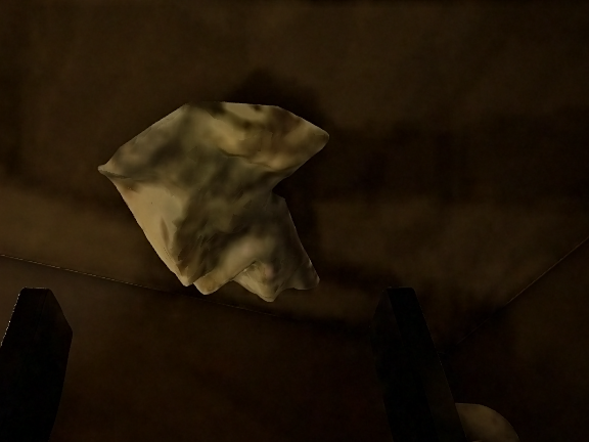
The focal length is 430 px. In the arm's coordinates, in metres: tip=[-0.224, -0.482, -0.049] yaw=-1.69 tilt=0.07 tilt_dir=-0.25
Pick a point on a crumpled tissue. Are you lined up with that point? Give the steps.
Crumpled tissue: at (176, 180)
Going straight down, the gripper lands at: (224, 216)
Error right in the picture ≈ -0.012 m
Error up in the picture ≈ 0.020 m
Picture right, in the arm's axes = (cos(yaw), sin(yaw)) = (cos(-1.69), sin(-1.69)) = (-0.119, -0.993)
Picture up, in the arm's axes = (-sin(yaw), cos(yaw)) = (0.993, -0.119)
Move = error right × picture right + error up × picture up = -0.012 × (-0.119, -0.993) + 0.020 × (0.993, -0.119) = (0.021, 0.010) m
Target = tip + move = (-0.224, -0.482) + (0.021, 0.010) = (-0.203, -0.472) m
Length of the move = √(0.021² + 0.010²) = 0.023 m
Lined up (within 0.02 m)? 0.023 ≥ 0.02, so no
